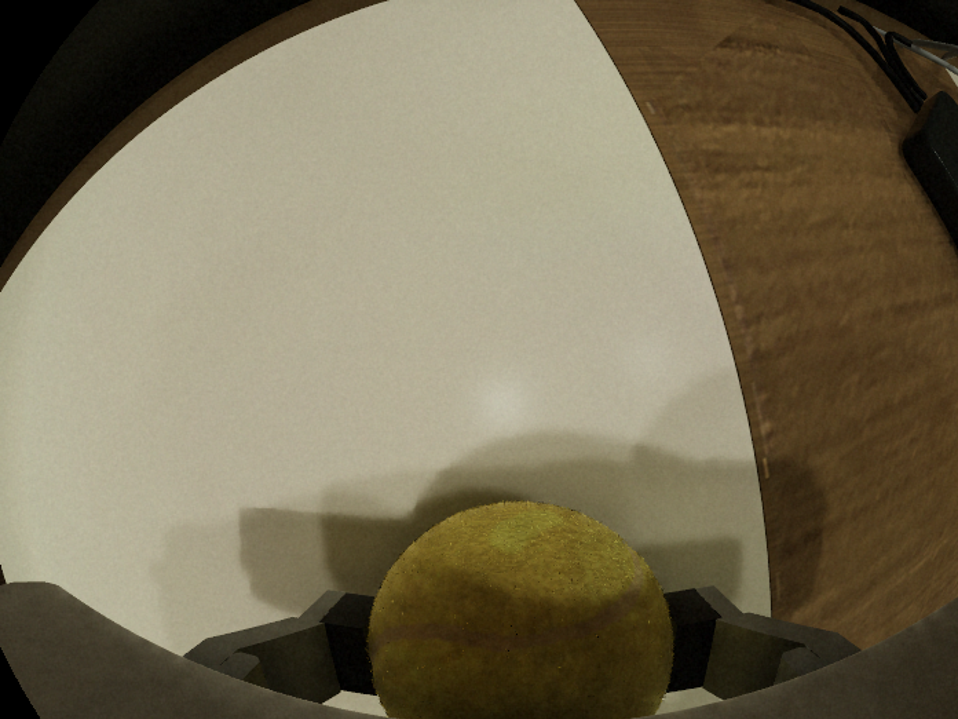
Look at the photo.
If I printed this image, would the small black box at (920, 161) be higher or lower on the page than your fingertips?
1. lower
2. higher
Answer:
2
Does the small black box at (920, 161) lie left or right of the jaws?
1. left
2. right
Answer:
2
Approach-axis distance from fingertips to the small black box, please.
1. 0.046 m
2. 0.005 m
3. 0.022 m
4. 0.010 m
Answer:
3
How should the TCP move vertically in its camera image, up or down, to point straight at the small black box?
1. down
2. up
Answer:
2
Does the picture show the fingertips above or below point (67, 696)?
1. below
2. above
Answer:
2
